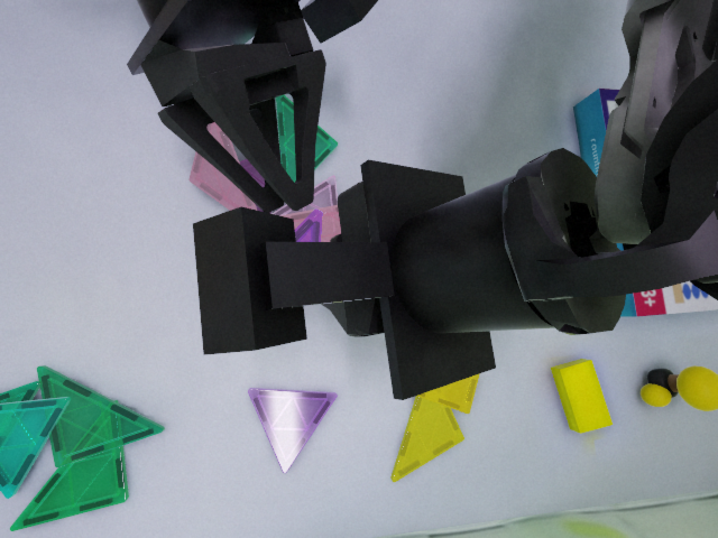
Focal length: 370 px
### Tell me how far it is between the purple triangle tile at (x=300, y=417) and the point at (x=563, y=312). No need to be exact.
9 inches.

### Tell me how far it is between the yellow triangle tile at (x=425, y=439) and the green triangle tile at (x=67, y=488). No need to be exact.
10 inches.

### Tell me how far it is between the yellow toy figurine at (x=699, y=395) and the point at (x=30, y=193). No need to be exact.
22 inches.

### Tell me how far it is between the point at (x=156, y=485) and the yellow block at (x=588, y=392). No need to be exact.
15 inches.

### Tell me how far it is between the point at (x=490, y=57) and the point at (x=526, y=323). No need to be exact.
14 inches.

